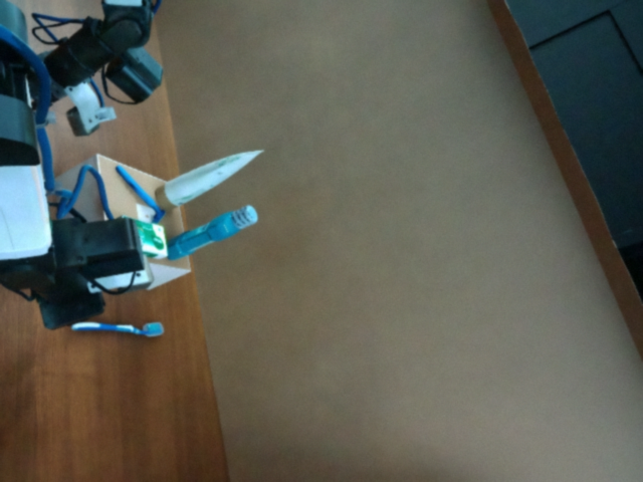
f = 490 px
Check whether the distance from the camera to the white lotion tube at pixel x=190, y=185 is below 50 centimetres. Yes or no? No.
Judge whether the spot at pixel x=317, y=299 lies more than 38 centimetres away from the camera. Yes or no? Yes.
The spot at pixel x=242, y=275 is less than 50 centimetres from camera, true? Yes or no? No.
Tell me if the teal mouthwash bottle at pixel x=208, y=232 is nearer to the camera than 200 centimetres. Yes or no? Yes.
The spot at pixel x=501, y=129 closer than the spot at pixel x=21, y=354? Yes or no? No.
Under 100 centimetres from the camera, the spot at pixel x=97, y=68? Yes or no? Yes.
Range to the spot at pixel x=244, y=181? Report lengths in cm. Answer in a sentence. The image puts the spot at pixel x=244, y=181 at a depth of 107.7 centimetres.
